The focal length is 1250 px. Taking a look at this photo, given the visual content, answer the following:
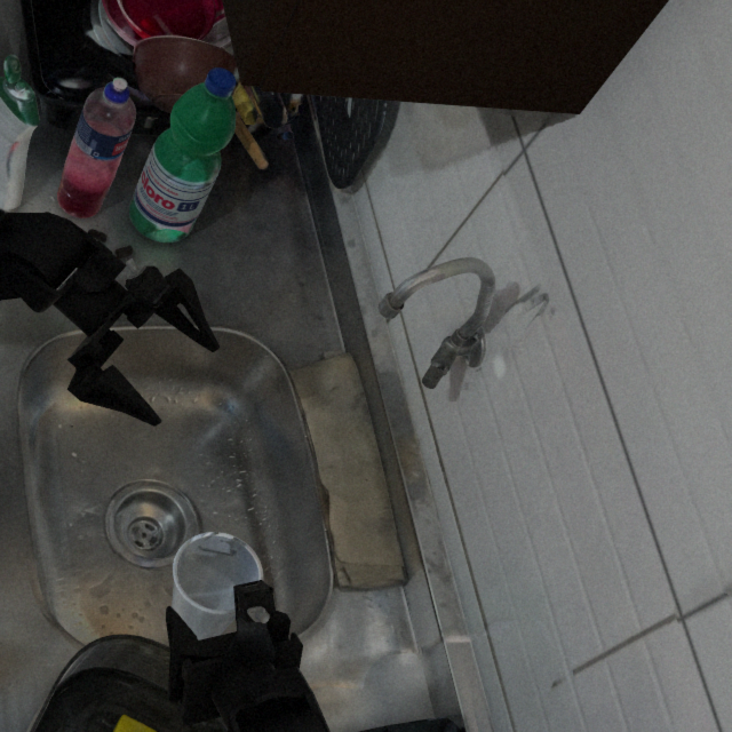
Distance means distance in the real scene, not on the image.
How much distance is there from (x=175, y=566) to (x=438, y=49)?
509 millimetres

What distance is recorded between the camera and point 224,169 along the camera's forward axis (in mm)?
1765

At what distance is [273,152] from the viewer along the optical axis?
1.814m

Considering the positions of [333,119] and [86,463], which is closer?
[86,463]

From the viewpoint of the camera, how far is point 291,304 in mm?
1694

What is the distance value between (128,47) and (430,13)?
746 mm

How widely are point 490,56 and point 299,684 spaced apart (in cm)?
58.2

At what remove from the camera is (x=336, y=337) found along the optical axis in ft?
5.564

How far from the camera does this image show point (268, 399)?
1.679 m

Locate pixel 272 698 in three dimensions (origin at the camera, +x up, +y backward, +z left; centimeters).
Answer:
(-26.2, -98.6, 7.3)

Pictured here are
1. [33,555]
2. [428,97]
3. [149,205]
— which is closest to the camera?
[428,97]

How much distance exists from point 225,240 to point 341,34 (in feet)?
2.180

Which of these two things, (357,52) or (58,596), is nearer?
(357,52)

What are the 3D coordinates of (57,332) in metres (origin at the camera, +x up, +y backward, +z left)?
(0.042, -1.545, 0.380)

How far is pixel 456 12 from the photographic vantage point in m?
1.081

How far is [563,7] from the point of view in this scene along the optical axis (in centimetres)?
110.7

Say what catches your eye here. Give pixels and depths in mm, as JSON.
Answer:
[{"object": "tap spout", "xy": [390, 311], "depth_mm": 1254}, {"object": "pink dish soap bottle", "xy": [100, 119], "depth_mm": 1480}, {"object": "green bleach bottle", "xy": [184, 193], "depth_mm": 1576}, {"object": "grey wall tap", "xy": [478, 344], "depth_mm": 1432}, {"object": "beige folded cloth", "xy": [351, 458], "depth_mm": 1605}]

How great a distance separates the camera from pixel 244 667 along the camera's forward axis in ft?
3.336
